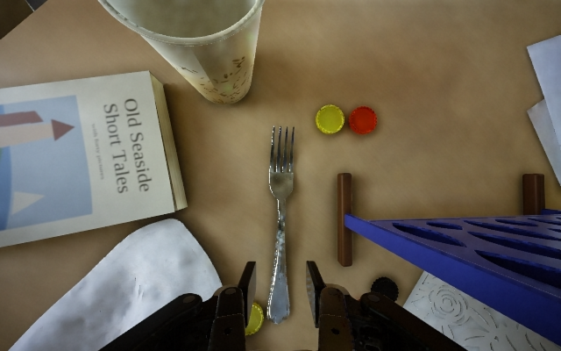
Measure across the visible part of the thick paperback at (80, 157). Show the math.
Physical size ≈ 12.9 cm
Opposite edges: (66, 80), (94, 228)
Size in pixels = √((94 - 66)² + (228 - 80)²) = 151 px
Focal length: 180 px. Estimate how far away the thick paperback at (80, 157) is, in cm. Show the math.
Depth = focal length × physical size / size in pixels = 180 × 12.9 / 151 = 15.4 cm
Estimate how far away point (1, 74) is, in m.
0.17
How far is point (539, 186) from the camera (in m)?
0.23
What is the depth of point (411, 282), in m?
0.22
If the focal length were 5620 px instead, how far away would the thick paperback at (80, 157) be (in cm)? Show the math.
Depth = focal length × physical size / size in pixels = 5620 × 12.9 / 151 = 480.1 cm
